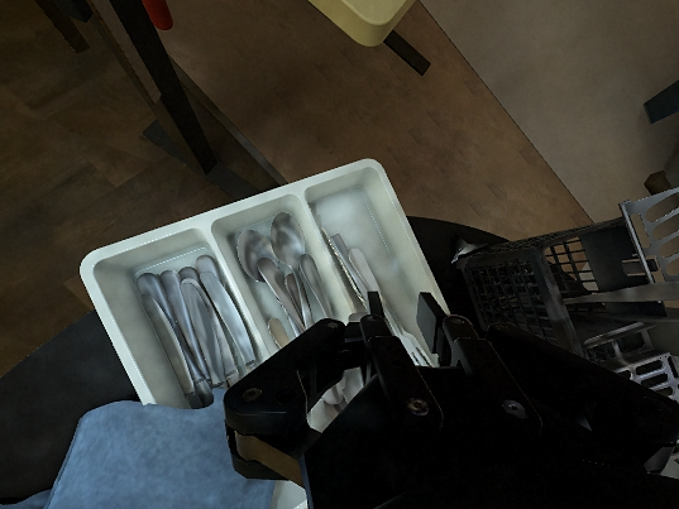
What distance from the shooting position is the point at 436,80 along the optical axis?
4.337ft

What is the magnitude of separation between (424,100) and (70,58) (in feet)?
4.467

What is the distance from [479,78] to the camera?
1.387 metres

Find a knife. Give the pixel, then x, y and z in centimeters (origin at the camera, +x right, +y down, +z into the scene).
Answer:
[214,284], at (-12.5, 3.3, 26.9)

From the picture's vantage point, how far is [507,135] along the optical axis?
137.1cm

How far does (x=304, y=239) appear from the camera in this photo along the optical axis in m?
0.299

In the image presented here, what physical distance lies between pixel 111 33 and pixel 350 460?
412 mm

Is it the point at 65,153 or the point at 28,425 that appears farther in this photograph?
the point at 65,153

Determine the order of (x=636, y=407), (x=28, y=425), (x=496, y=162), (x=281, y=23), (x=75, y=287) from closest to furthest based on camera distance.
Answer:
(x=636, y=407), (x=28, y=425), (x=75, y=287), (x=281, y=23), (x=496, y=162)

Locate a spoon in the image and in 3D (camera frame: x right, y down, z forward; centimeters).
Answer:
(272, 272), at (-7.0, 2.1, 28.3)

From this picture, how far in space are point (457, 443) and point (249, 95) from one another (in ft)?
4.233

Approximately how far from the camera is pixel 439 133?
1.275m

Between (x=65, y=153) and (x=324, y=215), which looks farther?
(x=65, y=153)

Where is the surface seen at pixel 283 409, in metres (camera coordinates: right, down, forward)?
(-0.015, 0.043, 0.070)

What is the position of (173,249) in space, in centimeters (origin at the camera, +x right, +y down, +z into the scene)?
(-16.1, -0.3, 26.5)

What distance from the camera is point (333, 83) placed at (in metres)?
1.189

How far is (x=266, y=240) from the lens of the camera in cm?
28.7

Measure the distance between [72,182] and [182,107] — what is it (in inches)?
21.50

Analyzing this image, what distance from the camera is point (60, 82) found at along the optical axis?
962 mm
